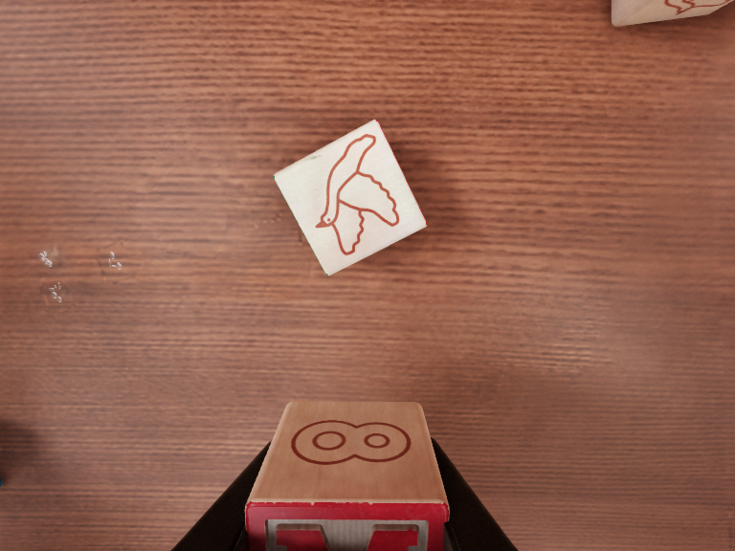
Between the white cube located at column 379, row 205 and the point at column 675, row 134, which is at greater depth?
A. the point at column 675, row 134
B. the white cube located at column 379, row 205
A

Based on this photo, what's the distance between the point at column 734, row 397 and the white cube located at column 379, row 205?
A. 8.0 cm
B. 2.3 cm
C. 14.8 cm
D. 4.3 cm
C

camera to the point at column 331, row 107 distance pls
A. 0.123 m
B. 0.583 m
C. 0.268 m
A

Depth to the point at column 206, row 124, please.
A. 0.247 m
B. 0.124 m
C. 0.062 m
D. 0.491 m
B

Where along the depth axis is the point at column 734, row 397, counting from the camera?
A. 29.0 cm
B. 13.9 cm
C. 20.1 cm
B

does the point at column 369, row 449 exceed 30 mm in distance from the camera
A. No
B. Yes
B

